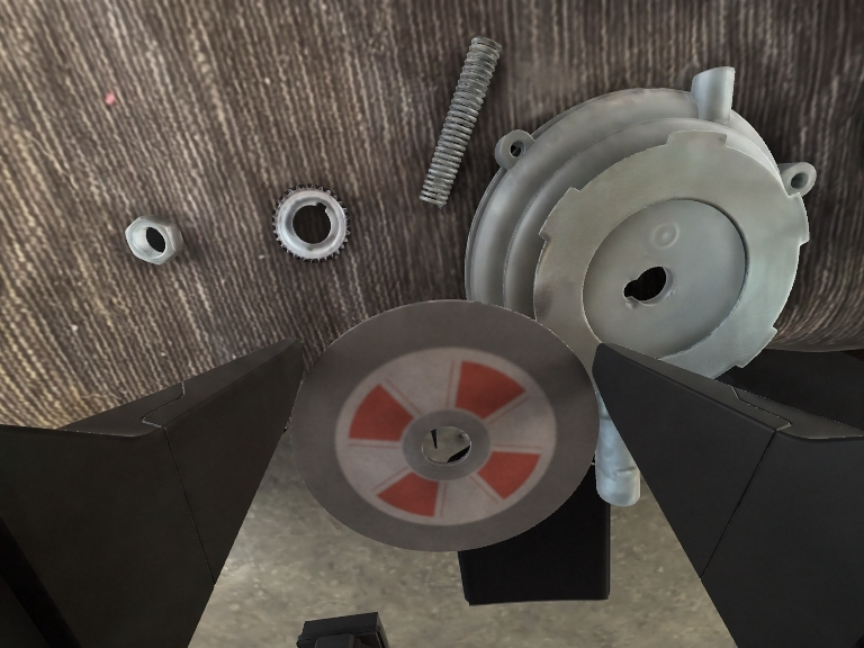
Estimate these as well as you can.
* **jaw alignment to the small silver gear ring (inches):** 2.1 to the left and 0.8 up
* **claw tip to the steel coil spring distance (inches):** 4.6
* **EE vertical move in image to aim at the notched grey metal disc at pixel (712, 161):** up
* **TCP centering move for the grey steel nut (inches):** 5.0 to the left and 0.6 up
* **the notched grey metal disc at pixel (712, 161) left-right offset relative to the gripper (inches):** 3.7 to the right
